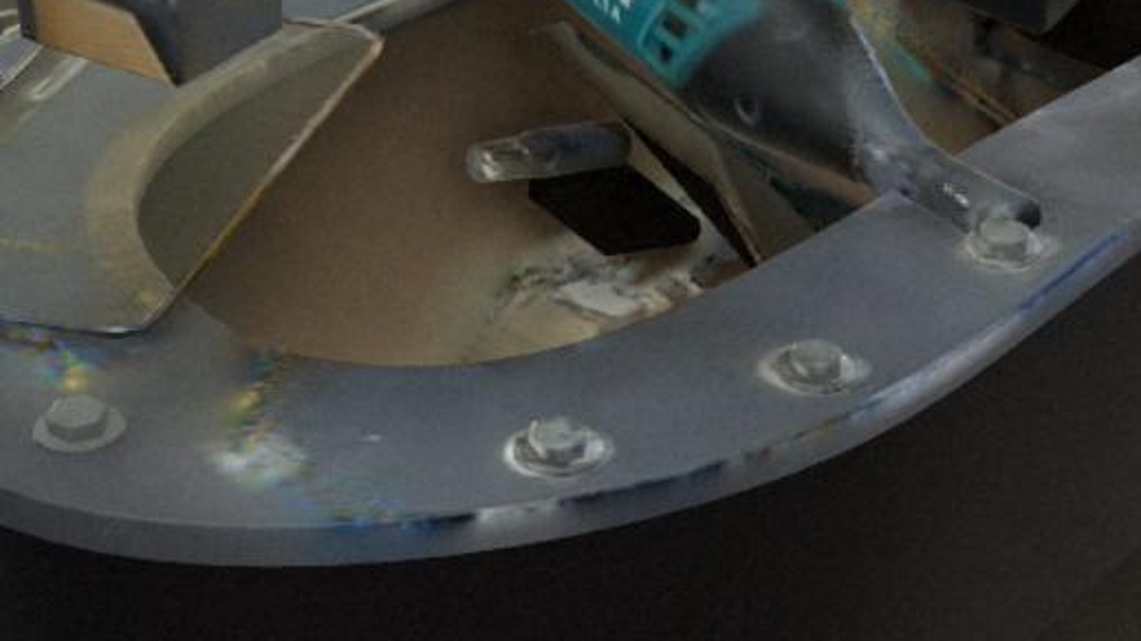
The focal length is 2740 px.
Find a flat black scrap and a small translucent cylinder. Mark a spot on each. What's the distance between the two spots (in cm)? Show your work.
Flat black scrap: pixel (587, 210), depth ≈ 73.8 cm
Small translucent cylinder: pixel (556, 144), depth ≈ 72.4 cm
Offset across the image ≈ 1.8 cm
Depth offset = 73.8 - 72.4 = 1.4 cm
Straight-line distance = sqrt(offset across the image^2 + depth offset^2) = sqrt(1.8^2 + 1.4^2) = 2.3 cm
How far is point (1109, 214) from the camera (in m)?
0.62
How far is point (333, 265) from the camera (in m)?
0.69
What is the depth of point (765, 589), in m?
0.56
